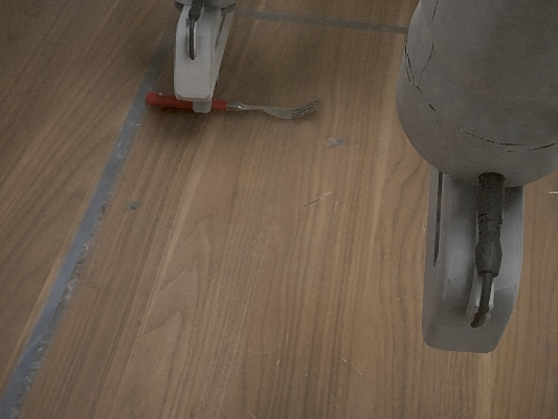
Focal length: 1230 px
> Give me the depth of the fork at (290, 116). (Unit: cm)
127.8 centimeters
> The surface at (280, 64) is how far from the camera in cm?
137.8 centimeters
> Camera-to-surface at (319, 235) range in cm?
111.5 centimeters
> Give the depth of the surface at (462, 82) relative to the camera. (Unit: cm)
48.3 centimeters
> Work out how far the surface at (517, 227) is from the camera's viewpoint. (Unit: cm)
54.1 centimeters
